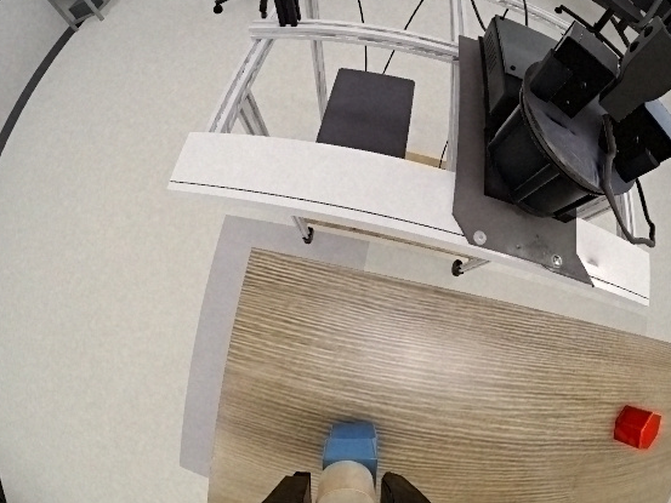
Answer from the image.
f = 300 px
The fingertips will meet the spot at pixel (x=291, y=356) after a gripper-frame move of 3.5 cm to the left, 6.7 cm up and 6.8 cm forward.
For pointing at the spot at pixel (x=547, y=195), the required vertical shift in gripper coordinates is up.
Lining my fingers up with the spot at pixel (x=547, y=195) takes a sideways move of 14.3 cm to the right.
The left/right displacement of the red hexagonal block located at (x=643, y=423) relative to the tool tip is 27.7 cm to the right.
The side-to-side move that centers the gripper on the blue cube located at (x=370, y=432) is 1.8 cm to the right.
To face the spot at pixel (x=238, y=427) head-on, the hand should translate 7.7 cm to the left and 1.0 cm up.
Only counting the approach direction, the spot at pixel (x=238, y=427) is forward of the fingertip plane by 7.1 cm.
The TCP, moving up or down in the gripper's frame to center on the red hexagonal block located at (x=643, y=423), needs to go 1.8 cm down.
